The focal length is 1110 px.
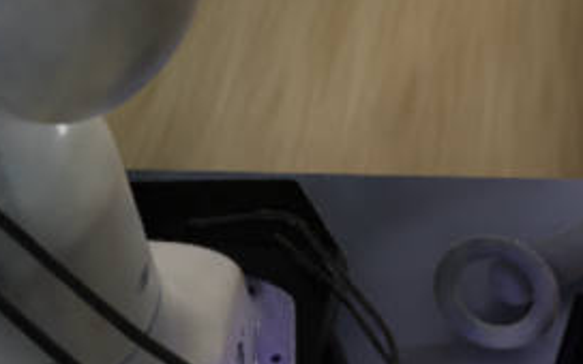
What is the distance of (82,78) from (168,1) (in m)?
0.03

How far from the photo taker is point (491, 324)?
0.67 metres

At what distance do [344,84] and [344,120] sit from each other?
0.05m

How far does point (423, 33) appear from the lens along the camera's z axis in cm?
92.4

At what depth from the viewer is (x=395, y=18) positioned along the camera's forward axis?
947 millimetres

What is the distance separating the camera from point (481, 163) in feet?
2.60

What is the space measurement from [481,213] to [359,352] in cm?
14.1

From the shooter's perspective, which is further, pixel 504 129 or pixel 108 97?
pixel 504 129

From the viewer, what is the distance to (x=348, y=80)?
889 mm

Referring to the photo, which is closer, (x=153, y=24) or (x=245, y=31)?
(x=153, y=24)

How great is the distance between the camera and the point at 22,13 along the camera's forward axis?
25.9cm

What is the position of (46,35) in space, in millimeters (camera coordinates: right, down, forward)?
(-56, -34, 265)

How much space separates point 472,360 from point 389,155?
211 millimetres

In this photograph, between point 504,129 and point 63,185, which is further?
point 504,129

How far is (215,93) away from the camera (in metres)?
0.90

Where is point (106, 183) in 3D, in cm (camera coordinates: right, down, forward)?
(-6.6, 0.1, 40.7)

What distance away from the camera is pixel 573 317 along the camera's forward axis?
619 millimetres
